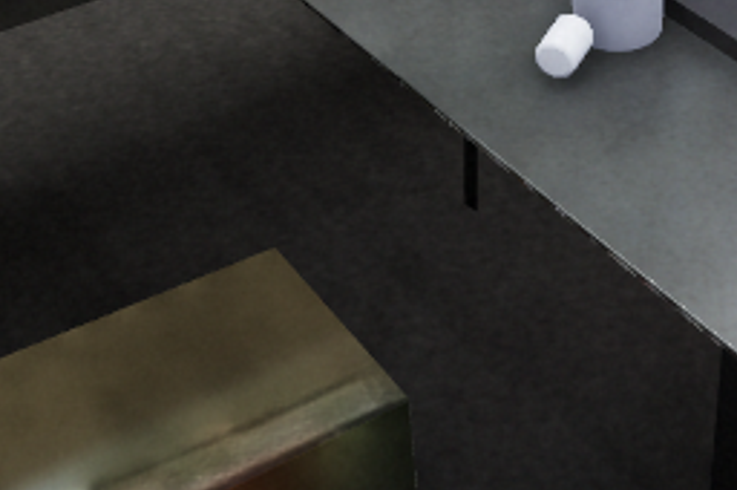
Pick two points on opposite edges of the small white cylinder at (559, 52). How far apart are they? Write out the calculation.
Actual size ≈ 3.4 cm
Endpoints: (547, 71), (581, 20)
Size in pixels = √((581 − 547)² + (71 − 20)²) = 61 px
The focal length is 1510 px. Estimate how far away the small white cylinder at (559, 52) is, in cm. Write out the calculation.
Distance from the camera = focal length × actual size ÷ size in pixels = 1510 × 3.4 ÷ 61 = 84.2 cm
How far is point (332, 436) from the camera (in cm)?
132.0
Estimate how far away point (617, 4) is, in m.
0.815
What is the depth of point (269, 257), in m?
1.484
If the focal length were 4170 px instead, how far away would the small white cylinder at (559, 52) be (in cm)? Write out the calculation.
Distance from the camera = focal length × actual size ÷ size in pixels = 4170 × 3.4 ÷ 61 = 232.4 cm
